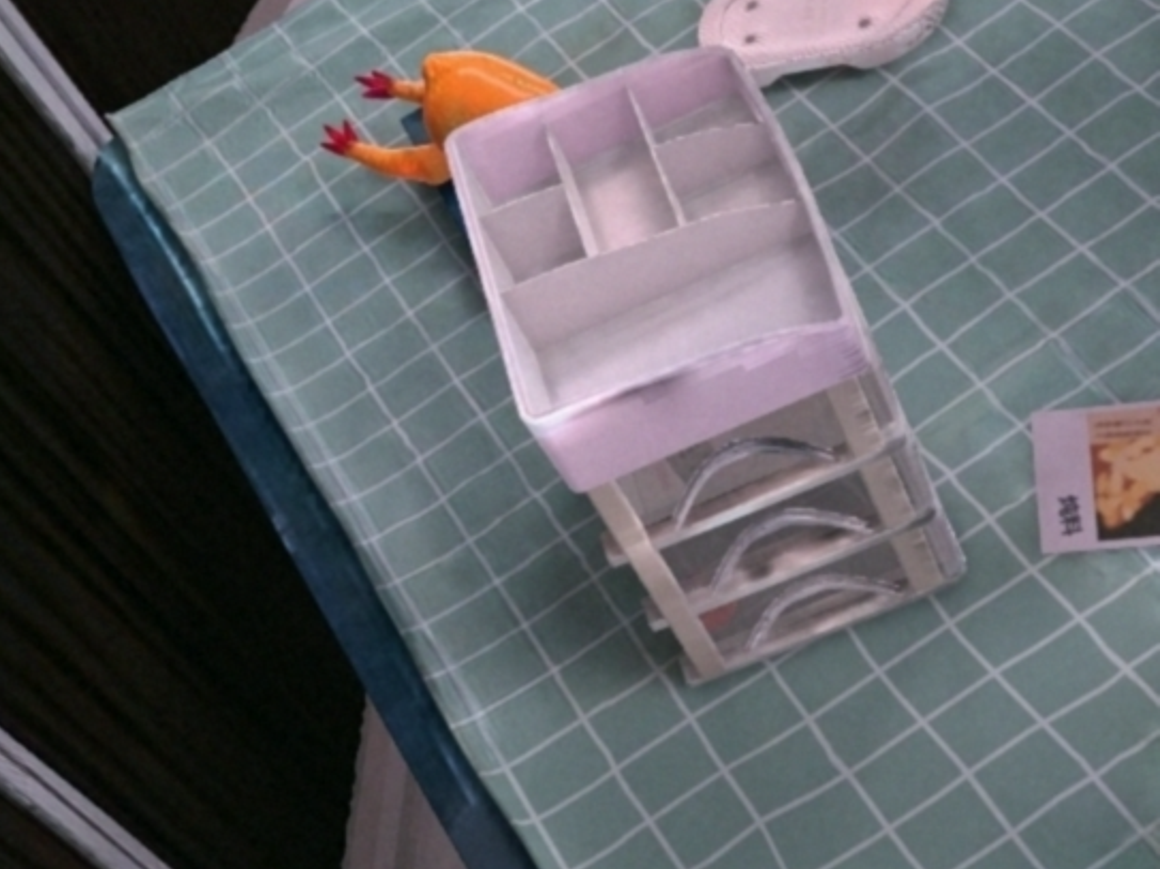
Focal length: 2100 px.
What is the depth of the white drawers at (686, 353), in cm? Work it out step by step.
Real span: about 31.5 cm
Endpoints: (574, 85), (808, 642)
Span in pixels = sqrt((808 - 574)^2 + (642 - 85)^2) = 604 px
Depth = focal length * real span / span in pixels = 2100 * 31.5 / 604 = 109.5 cm
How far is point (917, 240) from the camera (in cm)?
123.5
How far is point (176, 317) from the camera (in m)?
1.468
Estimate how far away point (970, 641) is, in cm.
107.1
